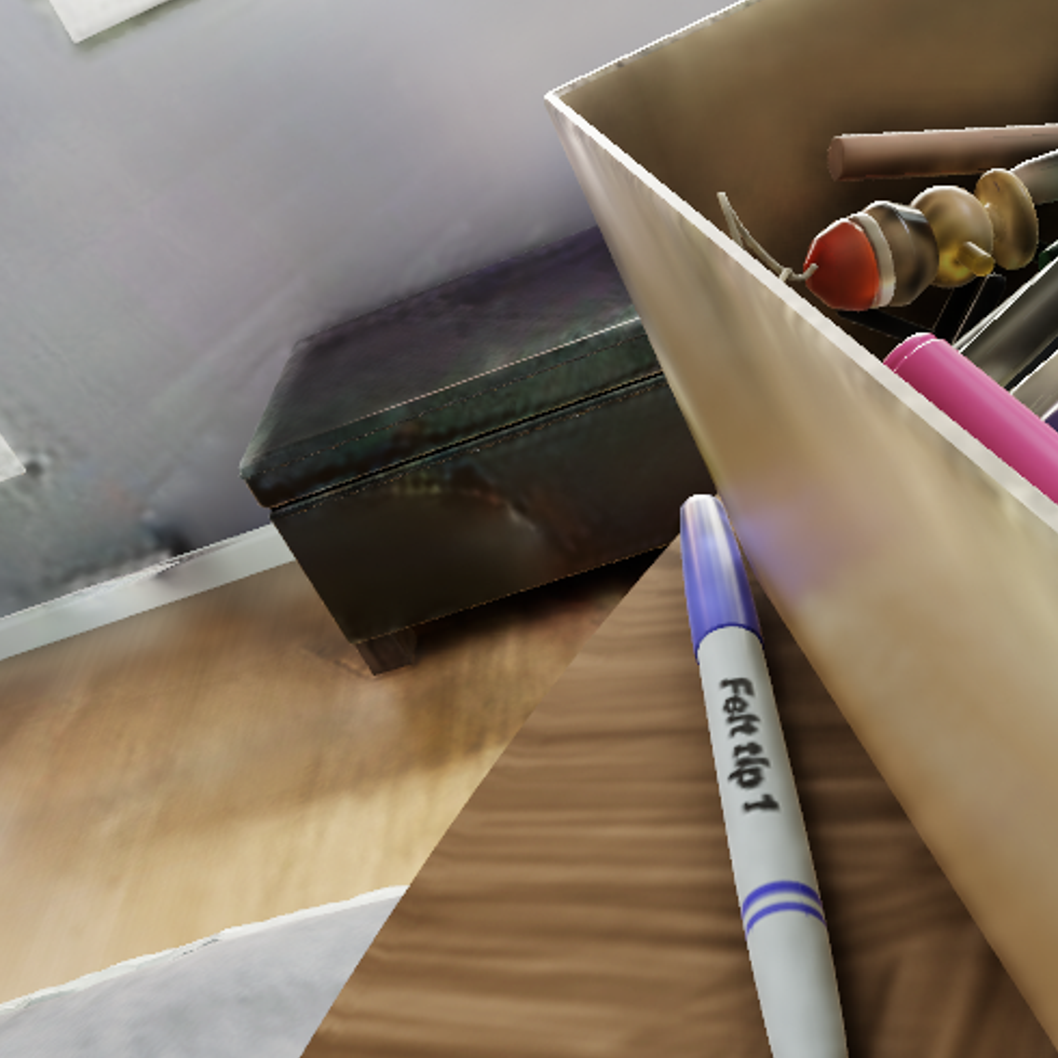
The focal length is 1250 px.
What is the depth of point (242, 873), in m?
1.74
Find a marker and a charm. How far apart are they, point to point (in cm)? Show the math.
Marker: at (743, 713), depth ≈ 20.4 cm
Charm: at (927, 249), depth ≈ 20.0 cm
Offset across the image ≈ 8.0 cm
Depth offset = 20.4 − 20.0 = 0.4 cm
Straight-line distance = √(offset across the image² + depth offset²) = √(8.0² + 0.4²) = 8.0 cm
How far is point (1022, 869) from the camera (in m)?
0.12
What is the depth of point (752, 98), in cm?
21.1
